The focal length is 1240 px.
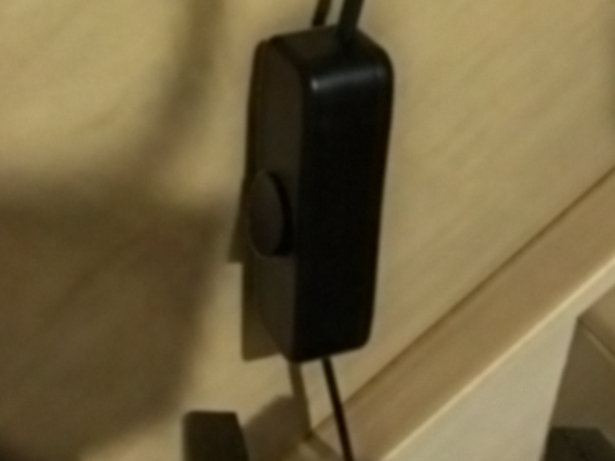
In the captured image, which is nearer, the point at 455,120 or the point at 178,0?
the point at 178,0

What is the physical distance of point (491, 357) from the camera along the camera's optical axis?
24.2cm

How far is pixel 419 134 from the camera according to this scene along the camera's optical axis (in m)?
0.23

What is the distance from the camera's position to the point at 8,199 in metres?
0.20

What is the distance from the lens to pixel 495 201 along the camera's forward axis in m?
0.24

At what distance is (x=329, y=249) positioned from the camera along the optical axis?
0.663ft

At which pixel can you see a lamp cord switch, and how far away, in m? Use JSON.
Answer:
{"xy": [312, 293], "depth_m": 0.206}

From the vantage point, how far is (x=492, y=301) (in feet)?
0.82

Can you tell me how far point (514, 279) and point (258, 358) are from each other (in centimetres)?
5.4

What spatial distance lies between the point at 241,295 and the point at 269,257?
0.080 ft

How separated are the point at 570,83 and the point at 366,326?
0.06 meters

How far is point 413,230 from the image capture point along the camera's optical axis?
0.777ft

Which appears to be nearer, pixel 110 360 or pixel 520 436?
pixel 110 360

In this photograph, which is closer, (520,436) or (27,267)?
(27,267)

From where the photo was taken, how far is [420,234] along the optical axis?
23.8cm

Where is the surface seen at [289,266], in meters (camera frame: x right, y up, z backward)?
(-0.003, -0.006, -0.206)

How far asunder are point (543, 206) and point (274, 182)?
70 mm

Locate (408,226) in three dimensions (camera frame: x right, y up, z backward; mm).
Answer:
(19, 1, -236)
